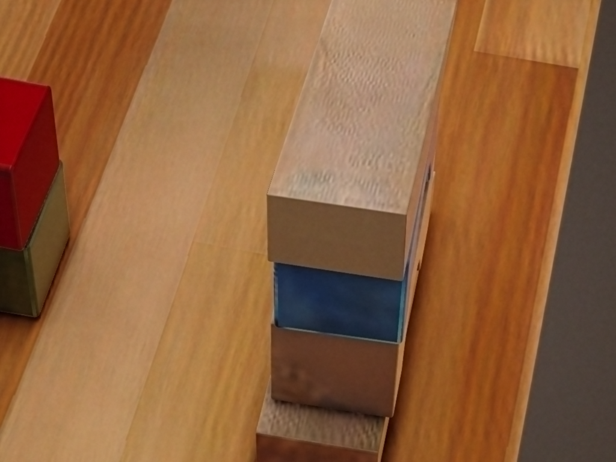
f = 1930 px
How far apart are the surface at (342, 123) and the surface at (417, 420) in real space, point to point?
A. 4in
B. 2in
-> A.
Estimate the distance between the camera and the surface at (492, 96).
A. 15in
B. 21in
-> B.
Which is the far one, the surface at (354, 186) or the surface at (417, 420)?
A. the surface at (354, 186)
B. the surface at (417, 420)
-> B.
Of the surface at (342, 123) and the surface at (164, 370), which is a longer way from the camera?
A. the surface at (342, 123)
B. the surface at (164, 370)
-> B.
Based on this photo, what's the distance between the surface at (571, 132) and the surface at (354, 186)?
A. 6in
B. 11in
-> A.
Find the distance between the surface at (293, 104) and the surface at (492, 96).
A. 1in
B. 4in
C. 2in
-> C.
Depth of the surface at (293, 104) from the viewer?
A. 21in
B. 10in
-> A.
